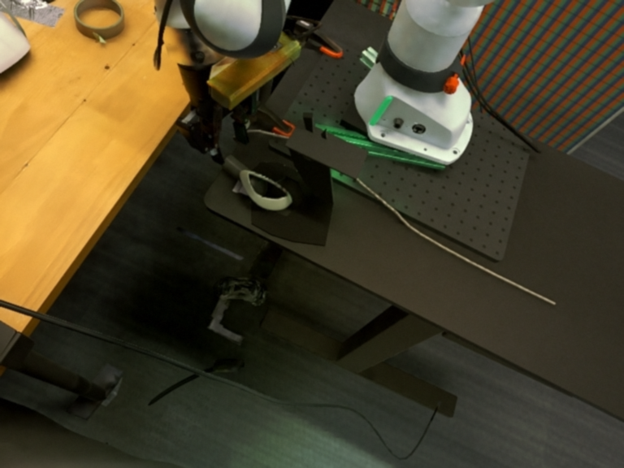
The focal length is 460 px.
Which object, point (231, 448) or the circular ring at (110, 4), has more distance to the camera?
Point (231, 448).
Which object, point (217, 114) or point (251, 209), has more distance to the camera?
Point (251, 209).
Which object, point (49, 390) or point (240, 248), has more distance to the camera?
Point (240, 248).
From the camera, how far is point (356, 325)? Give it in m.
About 1.59 m.
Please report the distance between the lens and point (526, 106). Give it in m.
About 1.59 m.
